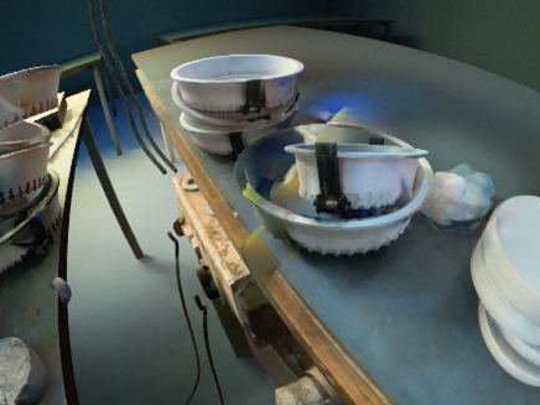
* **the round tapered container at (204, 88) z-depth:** 31cm.
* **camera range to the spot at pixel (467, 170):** 28cm.
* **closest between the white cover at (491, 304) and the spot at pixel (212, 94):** The white cover at (491, 304).
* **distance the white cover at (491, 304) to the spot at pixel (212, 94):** 33cm.
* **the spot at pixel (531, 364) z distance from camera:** 13cm.
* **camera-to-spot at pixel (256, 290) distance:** 27cm.
